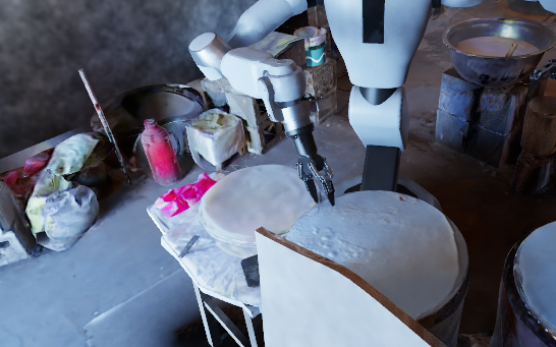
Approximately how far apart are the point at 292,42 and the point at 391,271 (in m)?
1.959

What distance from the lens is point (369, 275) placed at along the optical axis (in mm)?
924

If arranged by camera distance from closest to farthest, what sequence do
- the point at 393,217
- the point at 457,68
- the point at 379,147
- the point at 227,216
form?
the point at 393,217 → the point at 227,216 → the point at 379,147 → the point at 457,68

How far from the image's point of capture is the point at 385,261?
0.947m

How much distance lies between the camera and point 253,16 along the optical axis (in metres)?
1.338

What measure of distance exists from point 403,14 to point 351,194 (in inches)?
20.03

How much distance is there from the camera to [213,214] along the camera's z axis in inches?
59.96

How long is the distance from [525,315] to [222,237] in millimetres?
867

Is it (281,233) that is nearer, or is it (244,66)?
(244,66)

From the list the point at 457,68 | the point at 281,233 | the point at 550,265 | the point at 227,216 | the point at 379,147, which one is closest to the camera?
the point at 550,265

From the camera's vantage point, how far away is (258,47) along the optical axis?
2.649m

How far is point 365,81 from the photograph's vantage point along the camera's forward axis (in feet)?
4.796

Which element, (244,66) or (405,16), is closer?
(244,66)

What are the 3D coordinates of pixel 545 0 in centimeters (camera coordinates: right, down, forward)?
(72.6, -47.0, 128.5)

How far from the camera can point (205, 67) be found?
4.382 feet

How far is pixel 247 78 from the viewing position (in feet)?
3.771

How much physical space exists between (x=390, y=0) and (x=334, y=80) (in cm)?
174.0

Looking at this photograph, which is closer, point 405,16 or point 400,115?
point 405,16

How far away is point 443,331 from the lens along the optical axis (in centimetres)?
88.9

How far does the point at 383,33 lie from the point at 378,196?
1.560ft

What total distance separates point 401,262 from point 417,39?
67.7 cm

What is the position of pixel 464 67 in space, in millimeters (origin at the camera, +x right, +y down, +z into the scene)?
(911, -515, 2309)

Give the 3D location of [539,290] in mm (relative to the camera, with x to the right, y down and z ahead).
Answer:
(482, 216, 847)
